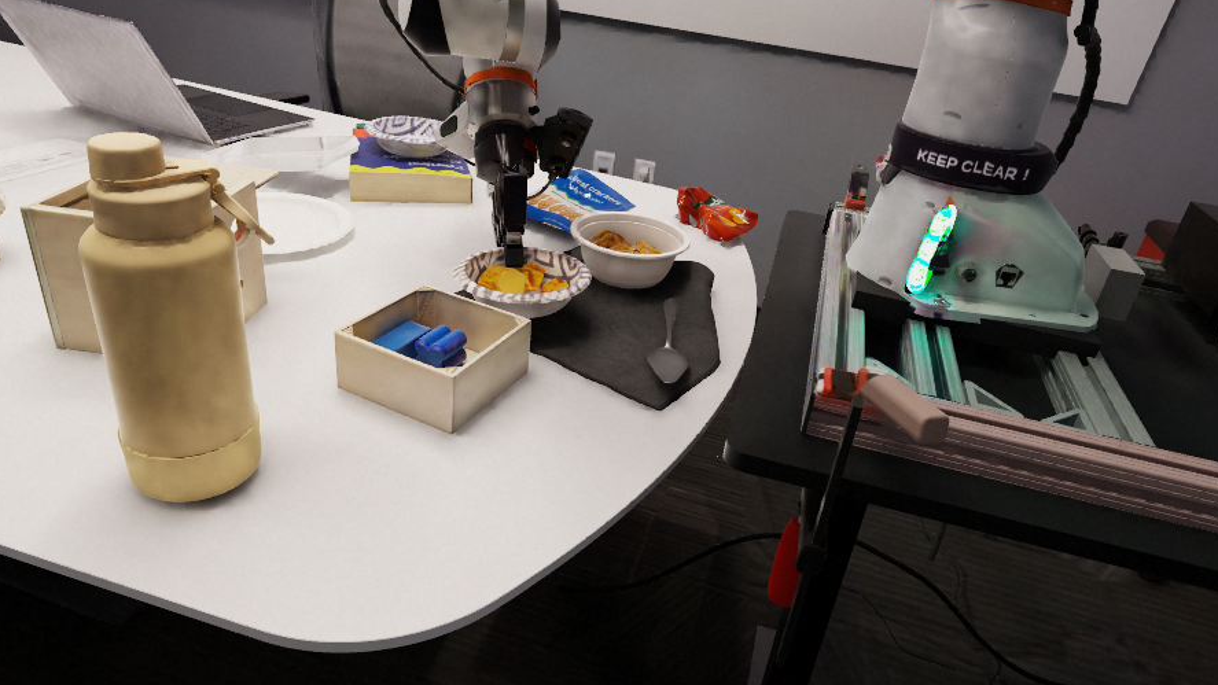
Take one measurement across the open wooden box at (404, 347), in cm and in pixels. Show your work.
Actual size ~ 16.8 cm
Endpoints: (340, 326), (512, 384)
Size in pixels = sqrt((512 - 340)**2 + (384 - 326)**2) = 182 px
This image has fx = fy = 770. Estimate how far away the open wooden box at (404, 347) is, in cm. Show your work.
Distance from the camera = focal length * actual size / size in pixels = 770 * 16.8 / 182 = 71.1 cm
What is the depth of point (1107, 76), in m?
2.017
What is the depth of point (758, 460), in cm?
53.8
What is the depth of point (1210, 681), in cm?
148.8
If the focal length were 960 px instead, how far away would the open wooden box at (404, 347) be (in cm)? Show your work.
Distance from the camera = focal length * actual size / size in pixels = 960 * 16.8 / 182 = 88.6 cm
